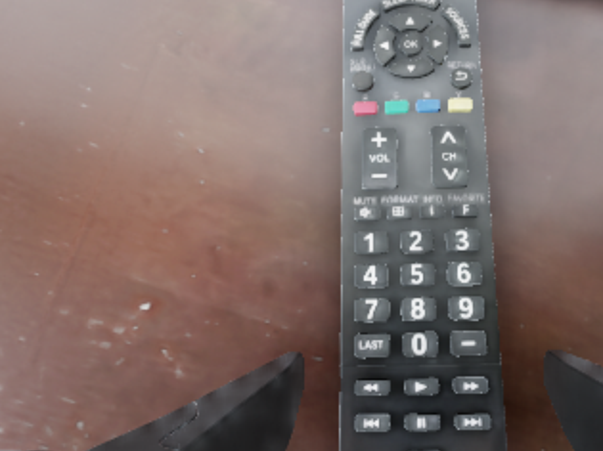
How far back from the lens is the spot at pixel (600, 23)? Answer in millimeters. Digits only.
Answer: 135
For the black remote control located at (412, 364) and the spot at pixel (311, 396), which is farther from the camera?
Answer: spot at pixel (311, 396)
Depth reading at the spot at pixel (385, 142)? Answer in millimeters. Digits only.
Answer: 121
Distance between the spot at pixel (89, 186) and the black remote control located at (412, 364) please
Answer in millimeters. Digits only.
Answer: 149
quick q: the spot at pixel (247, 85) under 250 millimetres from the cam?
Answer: yes
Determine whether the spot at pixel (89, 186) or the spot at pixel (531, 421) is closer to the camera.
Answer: spot at pixel (531, 421)
